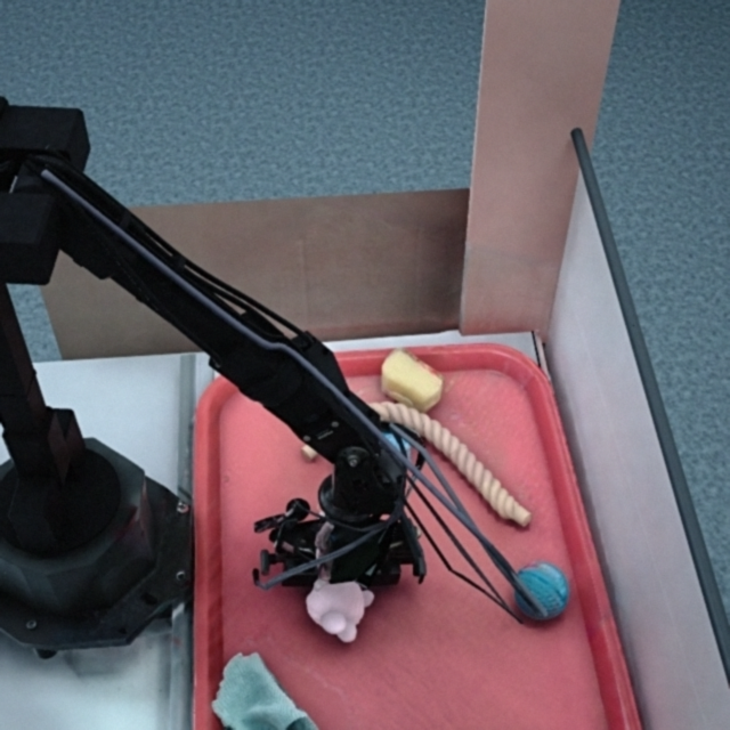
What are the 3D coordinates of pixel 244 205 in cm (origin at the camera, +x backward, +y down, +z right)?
(-91.2, -12.9, -9.8)

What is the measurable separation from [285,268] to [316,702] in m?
0.368

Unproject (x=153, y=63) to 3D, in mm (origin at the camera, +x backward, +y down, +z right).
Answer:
(-2560, -688, -482)

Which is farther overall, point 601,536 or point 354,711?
point 601,536

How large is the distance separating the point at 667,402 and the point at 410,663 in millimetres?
1220

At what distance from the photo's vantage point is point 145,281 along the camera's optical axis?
0.594 meters

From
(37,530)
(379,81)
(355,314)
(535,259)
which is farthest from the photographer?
(379,81)

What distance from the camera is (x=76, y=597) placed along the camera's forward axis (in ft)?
2.571

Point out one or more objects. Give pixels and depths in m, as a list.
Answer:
- cream twisted rope (472, 465): 0.902 m
- yellow sponge (412, 386): 0.940 m
- pink bunny (332, 606): 0.801 m

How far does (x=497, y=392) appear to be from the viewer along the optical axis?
0.974 meters

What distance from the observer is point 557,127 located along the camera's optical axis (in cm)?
85.2

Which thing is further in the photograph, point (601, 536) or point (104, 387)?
point (104, 387)

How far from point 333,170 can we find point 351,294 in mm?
1358

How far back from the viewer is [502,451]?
0.933 meters

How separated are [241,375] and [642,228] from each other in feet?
5.562

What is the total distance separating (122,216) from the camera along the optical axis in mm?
573

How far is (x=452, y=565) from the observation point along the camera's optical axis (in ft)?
2.833

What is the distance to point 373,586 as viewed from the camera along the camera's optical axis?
83.2 cm
